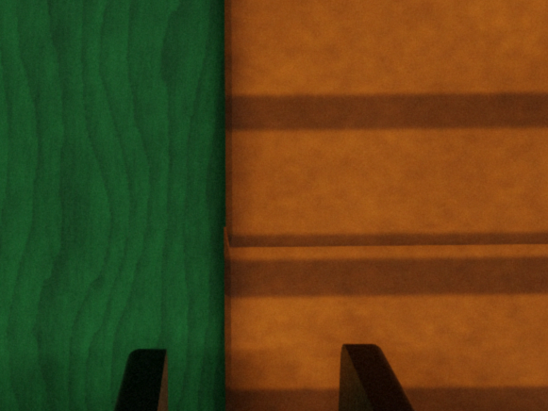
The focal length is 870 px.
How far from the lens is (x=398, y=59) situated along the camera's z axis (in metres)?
0.160

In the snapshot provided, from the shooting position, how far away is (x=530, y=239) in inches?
6.58

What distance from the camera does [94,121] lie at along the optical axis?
0.162 m

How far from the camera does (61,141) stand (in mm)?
162

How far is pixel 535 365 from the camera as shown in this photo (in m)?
0.170

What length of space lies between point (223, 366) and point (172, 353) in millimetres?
10

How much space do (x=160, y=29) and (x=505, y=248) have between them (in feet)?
0.250

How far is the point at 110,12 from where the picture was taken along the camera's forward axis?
160mm

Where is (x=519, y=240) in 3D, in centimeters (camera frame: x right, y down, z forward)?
(4.6, 0.7, 16.7)

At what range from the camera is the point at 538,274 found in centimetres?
16.8

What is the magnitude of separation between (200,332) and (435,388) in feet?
0.154

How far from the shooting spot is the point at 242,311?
16.5 cm

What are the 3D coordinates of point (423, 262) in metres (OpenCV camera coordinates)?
(0.028, 0.011, 0.166)

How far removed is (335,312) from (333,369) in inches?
0.45

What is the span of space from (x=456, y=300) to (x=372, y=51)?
4.9 centimetres

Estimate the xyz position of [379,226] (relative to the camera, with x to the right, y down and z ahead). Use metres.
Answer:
(0.020, 0.004, 0.164)

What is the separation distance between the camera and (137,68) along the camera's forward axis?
161 millimetres

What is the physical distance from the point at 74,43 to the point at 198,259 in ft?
0.153
